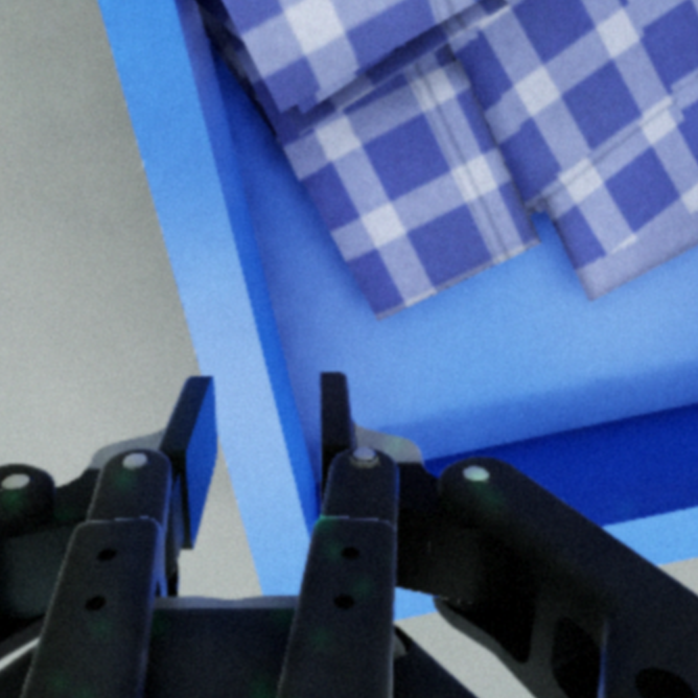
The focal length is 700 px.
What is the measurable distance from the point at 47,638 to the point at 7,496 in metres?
0.039

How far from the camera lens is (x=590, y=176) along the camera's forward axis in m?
0.289

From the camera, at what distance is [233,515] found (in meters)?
0.347

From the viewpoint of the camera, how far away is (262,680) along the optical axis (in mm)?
83

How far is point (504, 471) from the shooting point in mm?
120

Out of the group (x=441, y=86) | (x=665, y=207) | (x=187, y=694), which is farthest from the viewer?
(x=665, y=207)

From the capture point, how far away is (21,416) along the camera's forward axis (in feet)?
1.057

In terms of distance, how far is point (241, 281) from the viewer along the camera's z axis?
22.9 cm

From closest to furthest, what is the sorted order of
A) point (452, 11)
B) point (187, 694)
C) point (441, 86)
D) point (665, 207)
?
point (187, 694) < point (452, 11) < point (441, 86) < point (665, 207)

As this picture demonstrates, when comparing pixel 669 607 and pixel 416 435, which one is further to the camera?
pixel 416 435

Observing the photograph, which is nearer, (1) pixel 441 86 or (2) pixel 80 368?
(1) pixel 441 86

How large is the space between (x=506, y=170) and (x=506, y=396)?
0.108 metres

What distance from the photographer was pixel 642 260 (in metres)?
0.303

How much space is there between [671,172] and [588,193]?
39mm

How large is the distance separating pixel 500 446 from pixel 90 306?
0.654ft

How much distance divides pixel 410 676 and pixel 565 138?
249 mm

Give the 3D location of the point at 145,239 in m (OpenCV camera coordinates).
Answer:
(-0.089, -0.048, 0.300)

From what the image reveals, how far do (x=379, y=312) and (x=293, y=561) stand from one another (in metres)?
0.106

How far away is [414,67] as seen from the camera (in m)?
0.264

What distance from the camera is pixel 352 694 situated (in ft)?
0.243

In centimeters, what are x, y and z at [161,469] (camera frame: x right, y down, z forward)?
(-3.2, 2.0, 12.0)

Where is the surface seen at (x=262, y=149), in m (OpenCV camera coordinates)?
(-0.036, -0.083, 0.287)

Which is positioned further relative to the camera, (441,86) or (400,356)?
(400,356)
